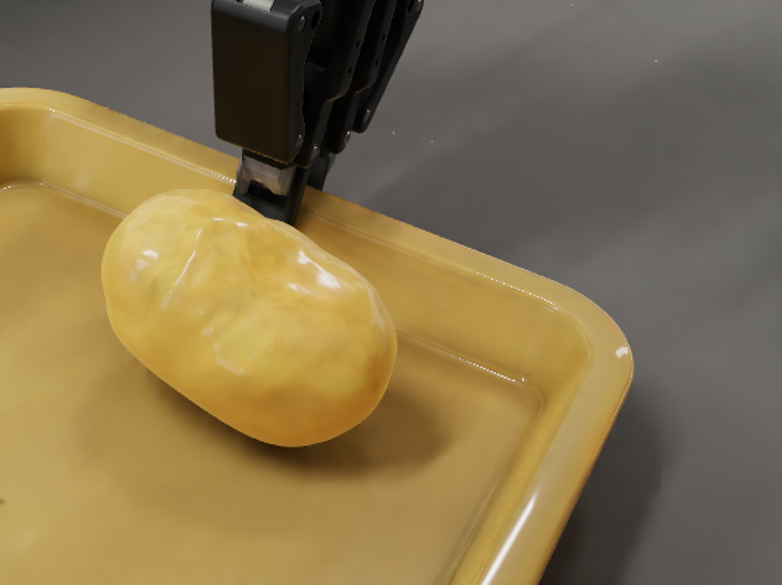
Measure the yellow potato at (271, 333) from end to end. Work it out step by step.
Real size ~ 9.1 cm
Endpoints: (117, 228), (376, 405)
Apparent size = sqrt((376 - 117)**2 + (405 - 228)**2) = 314 px
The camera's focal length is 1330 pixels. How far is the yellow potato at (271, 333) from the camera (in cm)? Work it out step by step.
Depth = focal length * real size / apparent size = 1330 * 9.1 / 314 = 38.5 cm
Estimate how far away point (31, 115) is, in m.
0.495
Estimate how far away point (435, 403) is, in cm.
43.5
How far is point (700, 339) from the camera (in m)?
0.502
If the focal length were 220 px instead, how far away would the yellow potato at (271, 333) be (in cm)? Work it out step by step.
Depth = focal length * real size / apparent size = 220 * 9.1 / 314 = 6.4 cm
